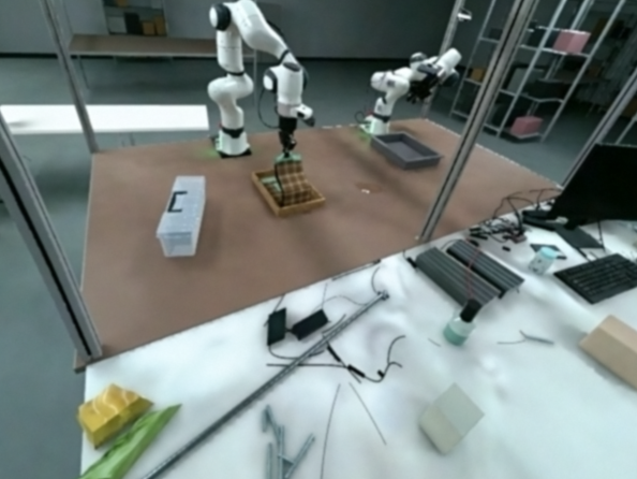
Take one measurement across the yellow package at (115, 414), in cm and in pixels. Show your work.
True size ≈ 9.0 cm
Opposite edges: (99, 394), (125, 427)
Size in pixels = √((125 - 99)² + (427 - 394)²) = 42 px
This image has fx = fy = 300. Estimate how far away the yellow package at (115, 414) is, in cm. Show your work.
Depth = focal length × true size / size in pixels = 300 × 9.0 / 42 = 64.3 cm
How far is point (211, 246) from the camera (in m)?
1.11
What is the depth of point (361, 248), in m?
1.18
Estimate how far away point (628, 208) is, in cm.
126.5
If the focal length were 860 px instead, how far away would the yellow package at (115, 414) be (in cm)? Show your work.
Depth = focal length × true size / size in pixels = 860 × 9.0 / 42 = 184.3 cm
